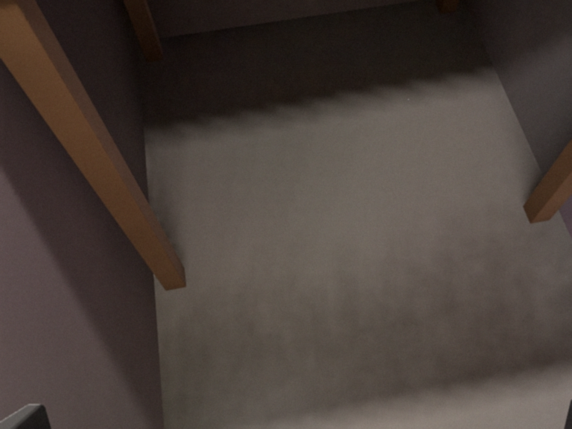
**Estimate how far from the lens the point at (354, 80) is.**
Looks like 1246 millimetres.

**Let me know whether the point at (16, 200) is farther from the camera than 1000 millimetres. Write 1 for yes and 0 for no.**
0

**What is the depth value of the point at (291, 247)?**
About 1065 millimetres from the camera.

**what depth is the point at (48, 288) at**
Approximately 552 millimetres.

**What is the depth value of the point at (369, 389)?**
938 millimetres or so.

**The point at (48, 288) to the point at (291, 247), how far?**
Straight line: 570 millimetres.

